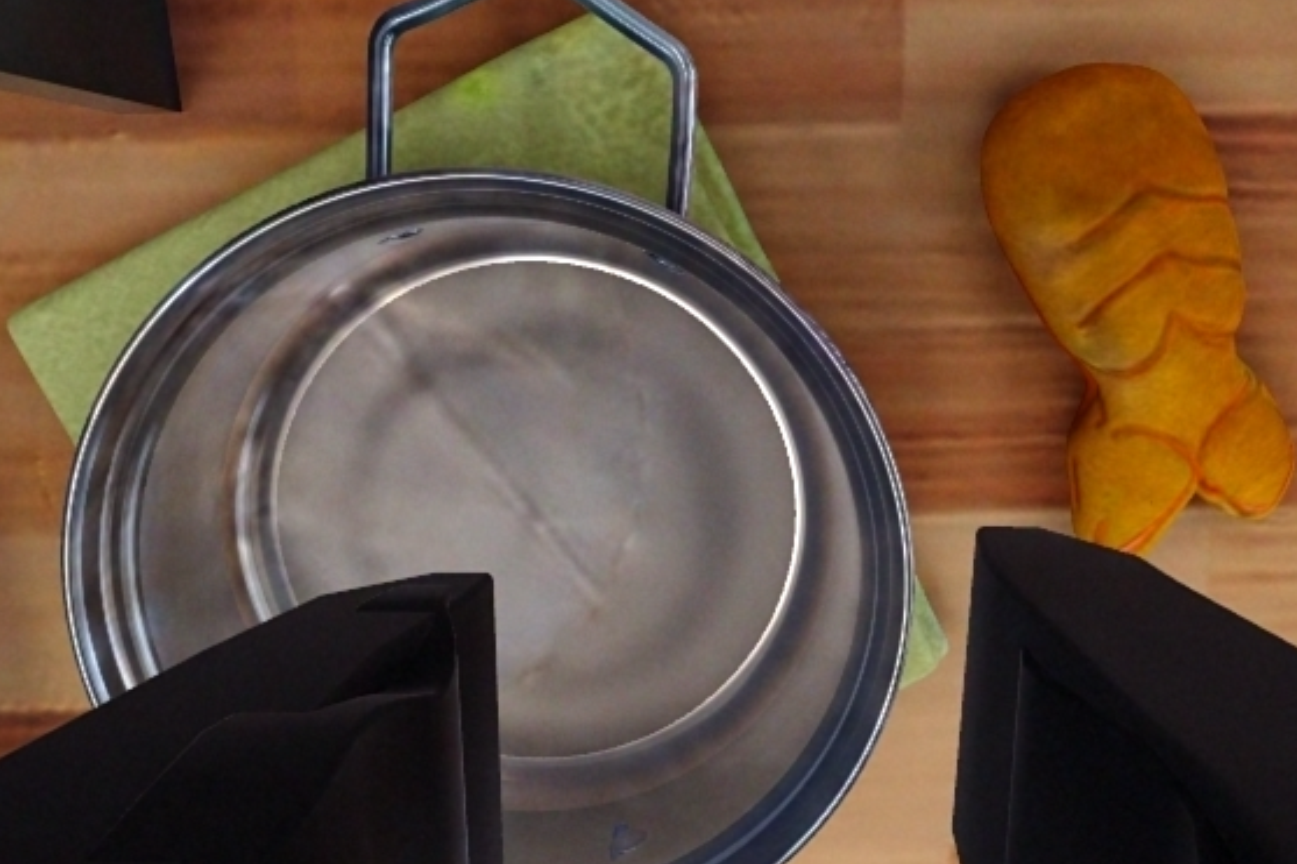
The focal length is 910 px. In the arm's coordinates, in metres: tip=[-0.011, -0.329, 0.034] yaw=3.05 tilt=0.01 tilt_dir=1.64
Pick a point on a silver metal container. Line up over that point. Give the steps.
Silver metal container: at (685, 776)
Where the gripper would land: (719, 472)
Offset right in the picture ~ -0.005 m
Offset up in the picture ~ -0.046 m
Picture right, in the arm's axes = (cos(yaw), sin(yaw)) = (cos(3.05), sin(3.05)) = (-0.996, 0.091)
Picture up, in the arm's axes = (-sin(yaw), cos(yaw)) = (-0.091, -0.996)
Move = offset right * picture right + offset up * picture up = -0.005 * (-0.996, 0.091) + (-0.046) * (-0.091, -0.996) = (0.009, 0.045) m
Target = tip + move = (-0.011, -0.329) + (0.009, 0.045) = (-0.002, -0.284) m
Distance to move = sqrt(0.009**2 + 0.045**2) = 0.046 m
Lined up before the move (within 0.02 m)? 0.046 >= 0.02, so no
